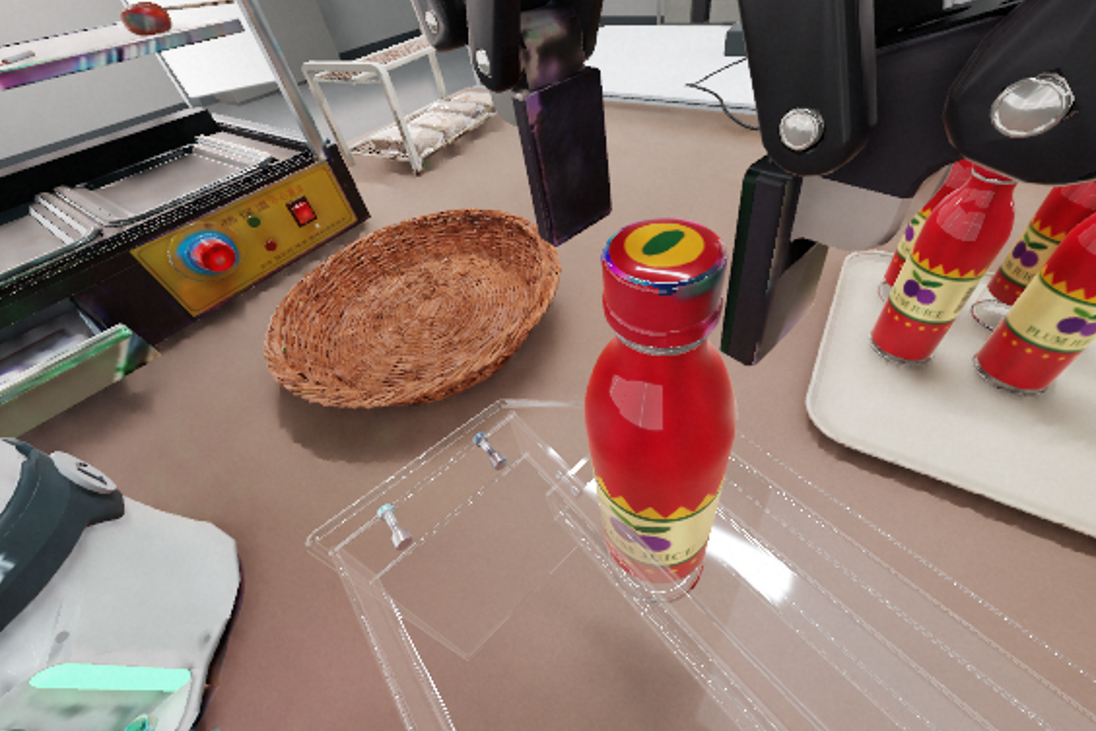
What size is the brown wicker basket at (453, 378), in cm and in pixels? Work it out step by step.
True size ≈ 28.4 cm
Opposite edges: (264, 354), (561, 270)
Size in the image = √((561 − 264)² + (354 − 270)²) = 309 px
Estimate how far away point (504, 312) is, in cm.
46.1
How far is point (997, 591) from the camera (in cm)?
26.1
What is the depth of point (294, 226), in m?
0.578
